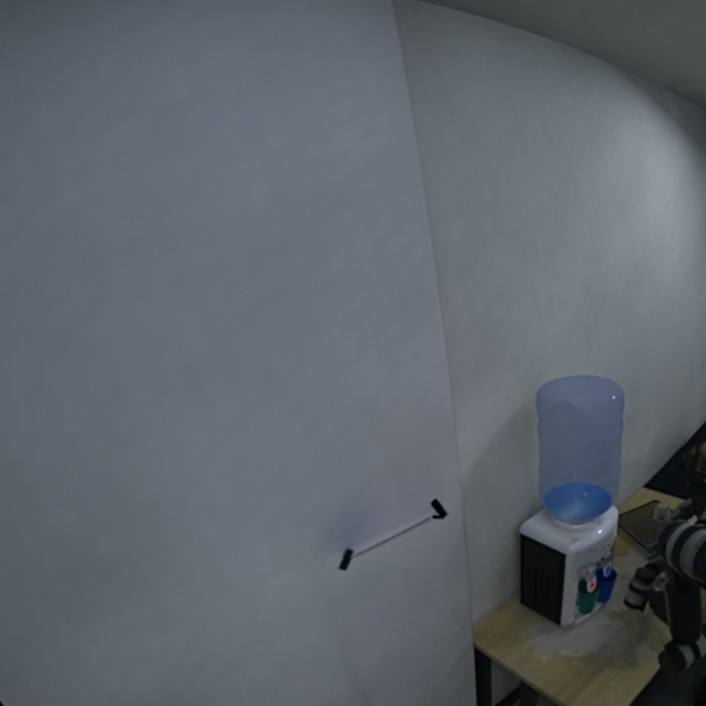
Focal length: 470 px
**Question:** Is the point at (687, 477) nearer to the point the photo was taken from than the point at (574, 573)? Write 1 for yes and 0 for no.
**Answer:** 0

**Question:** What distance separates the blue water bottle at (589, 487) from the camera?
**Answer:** 1.19 m.

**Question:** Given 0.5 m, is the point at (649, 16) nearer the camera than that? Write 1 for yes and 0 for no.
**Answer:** 0

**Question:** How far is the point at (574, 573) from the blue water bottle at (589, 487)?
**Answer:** 0.30 m.

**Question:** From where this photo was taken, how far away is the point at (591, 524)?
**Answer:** 1.26 m.

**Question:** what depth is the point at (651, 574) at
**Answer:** 0.99 m.

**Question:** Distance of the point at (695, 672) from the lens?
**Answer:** 1.15 m.

